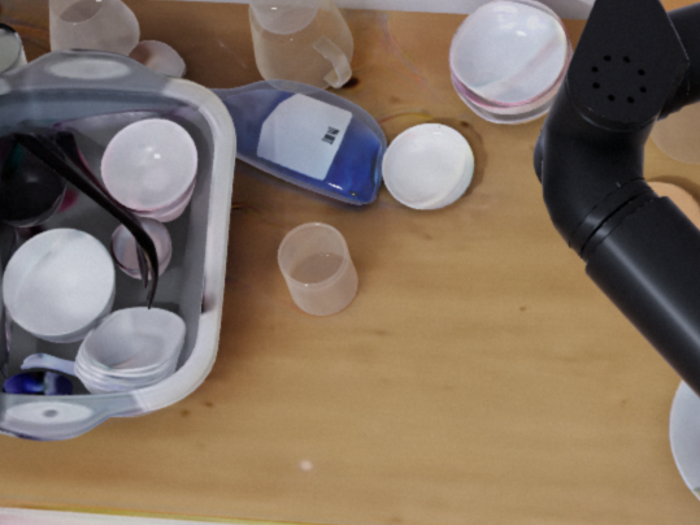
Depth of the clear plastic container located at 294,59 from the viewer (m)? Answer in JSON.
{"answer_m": 3.69}
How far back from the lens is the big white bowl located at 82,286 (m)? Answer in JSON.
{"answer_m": 3.67}
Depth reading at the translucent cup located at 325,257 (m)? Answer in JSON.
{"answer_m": 3.66}
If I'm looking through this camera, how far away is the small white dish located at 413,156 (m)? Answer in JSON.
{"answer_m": 3.68}
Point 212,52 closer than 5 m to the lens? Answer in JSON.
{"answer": true}
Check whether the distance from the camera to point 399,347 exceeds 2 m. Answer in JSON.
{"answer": true}
